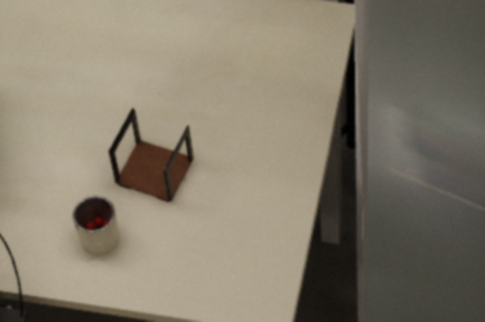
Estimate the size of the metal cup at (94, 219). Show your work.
True size: about 10.2 cm
Endpoints: (88, 196), (104, 254)
Size in the image = sqrt((104 - 88)^2 + (254 - 196)^2) = 60 px
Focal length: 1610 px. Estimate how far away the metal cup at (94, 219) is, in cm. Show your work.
Depth = focal length * true size / size in the image = 1610 * 10.2 / 60 = 273.7 cm
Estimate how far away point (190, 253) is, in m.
2.689
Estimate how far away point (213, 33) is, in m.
2.952
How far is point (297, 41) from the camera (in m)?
2.920
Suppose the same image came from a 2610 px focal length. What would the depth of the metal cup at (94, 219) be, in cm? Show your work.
Depth = focal length * true size / size in the image = 2610 * 10.2 / 60 = 443.7 cm
